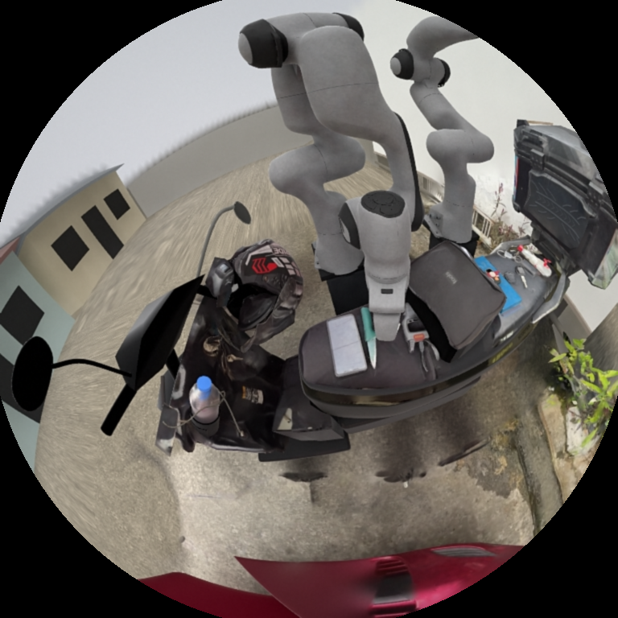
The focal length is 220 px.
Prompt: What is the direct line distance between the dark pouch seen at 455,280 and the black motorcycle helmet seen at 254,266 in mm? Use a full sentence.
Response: The dark pouch seen at 455,280 and the black motorcycle helmet seen at 254,266 sit about 459 millimeters from each other.

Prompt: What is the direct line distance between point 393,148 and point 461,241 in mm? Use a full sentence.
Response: Point 393,148 and point 461,241 sit about 531 millimeters from each other.

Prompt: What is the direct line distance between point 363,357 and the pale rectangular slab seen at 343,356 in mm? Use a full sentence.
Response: Point 363,357 and the pale rectangular slab seen at 343,356 sit about 49 millimeters from each other.

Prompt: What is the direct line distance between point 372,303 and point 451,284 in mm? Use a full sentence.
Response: Point 372,303 and point 451,284 sit about 189 millimeters from each other.

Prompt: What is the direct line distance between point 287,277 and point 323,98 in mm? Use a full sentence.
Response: Point 287,277 and point 323,98 sit about 449 millimeters from each other.

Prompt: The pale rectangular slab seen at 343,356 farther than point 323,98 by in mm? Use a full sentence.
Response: The difference in camera distance, the pale rectangular slab seen at 343,356 minus point 323,98, is 314 millimeters.

